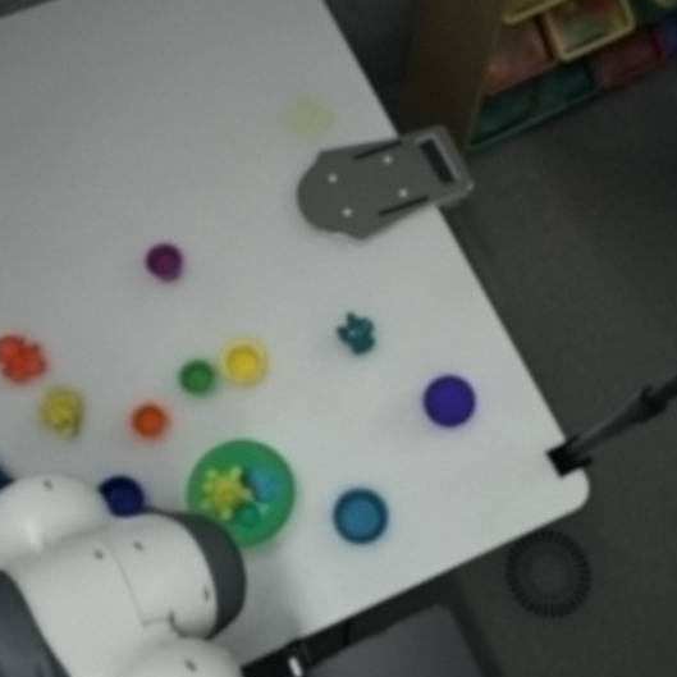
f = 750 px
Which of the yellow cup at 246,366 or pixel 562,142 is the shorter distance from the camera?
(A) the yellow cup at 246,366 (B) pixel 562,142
(A)
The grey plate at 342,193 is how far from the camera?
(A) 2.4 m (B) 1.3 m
(B)
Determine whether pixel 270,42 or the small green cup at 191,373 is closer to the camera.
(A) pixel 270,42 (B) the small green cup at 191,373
(B)
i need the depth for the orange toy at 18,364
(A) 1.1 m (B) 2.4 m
(A)
